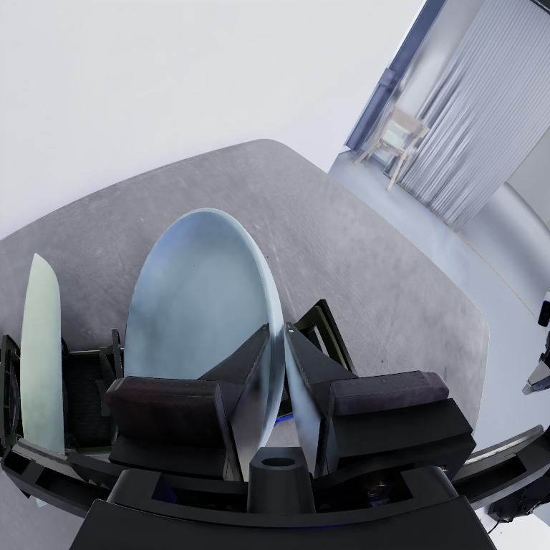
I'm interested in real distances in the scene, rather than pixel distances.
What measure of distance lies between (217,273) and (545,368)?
1.454 feet

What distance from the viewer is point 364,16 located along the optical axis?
543 millimetres

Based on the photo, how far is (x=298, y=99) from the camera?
0.684 meters

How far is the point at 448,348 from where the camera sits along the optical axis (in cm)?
46.2

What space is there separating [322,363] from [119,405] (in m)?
0.061

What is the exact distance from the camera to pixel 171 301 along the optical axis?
9.37 inches

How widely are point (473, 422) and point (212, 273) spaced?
510mm

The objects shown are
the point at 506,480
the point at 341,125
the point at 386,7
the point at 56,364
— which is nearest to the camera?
the point at 506,480

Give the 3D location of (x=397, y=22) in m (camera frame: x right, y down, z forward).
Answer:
(0.440, -0.909, 0.669)

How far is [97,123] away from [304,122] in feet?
2.152

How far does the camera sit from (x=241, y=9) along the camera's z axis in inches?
13.04

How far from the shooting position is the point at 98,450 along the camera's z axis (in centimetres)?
19.6

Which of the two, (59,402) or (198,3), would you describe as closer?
(59,402)

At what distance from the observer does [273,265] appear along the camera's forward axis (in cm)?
43.7

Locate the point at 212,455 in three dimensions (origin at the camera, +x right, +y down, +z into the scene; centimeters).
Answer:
(-1.4, 4.0, 5.4)

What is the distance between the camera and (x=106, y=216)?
38.2 centimetres

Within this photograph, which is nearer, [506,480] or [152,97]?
[506,480]
